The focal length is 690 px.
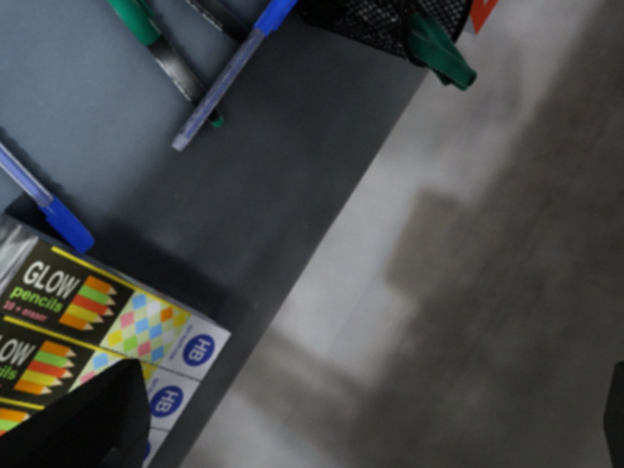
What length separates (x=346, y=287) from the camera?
27.85 inches

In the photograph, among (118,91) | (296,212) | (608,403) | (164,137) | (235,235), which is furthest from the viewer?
(296,212)

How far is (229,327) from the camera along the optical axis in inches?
23.33

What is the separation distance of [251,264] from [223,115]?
0.482ft

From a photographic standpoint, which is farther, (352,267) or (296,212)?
(352,267)

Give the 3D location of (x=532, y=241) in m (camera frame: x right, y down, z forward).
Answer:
(0.210, 0.007, 0.650)

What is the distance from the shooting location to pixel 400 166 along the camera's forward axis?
735 mm

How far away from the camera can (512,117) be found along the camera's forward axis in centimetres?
70.6

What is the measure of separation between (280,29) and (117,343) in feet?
0.786

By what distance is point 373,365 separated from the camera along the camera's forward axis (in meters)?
0.666

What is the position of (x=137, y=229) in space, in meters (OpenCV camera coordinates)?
(-0.115, -0.003, 0.461)

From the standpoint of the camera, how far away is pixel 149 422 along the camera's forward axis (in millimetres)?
121

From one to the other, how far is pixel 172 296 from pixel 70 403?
1.405 feet

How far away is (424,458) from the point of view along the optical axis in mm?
616

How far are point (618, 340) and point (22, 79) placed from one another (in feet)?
1.650

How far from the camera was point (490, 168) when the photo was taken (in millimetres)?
694

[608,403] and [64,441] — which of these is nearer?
[64,441]

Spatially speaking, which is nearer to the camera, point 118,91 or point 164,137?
point 118,91

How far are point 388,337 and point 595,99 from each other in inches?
12.31

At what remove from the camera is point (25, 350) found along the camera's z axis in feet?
1.265

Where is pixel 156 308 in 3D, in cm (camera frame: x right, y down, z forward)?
(-10.1, 4.9, 45.6)

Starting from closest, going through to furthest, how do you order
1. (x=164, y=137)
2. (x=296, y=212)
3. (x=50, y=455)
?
1. (x=50, y=455)
2. (x=164, y=137)
3. (x=296, y=212)

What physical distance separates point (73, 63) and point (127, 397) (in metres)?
0.304
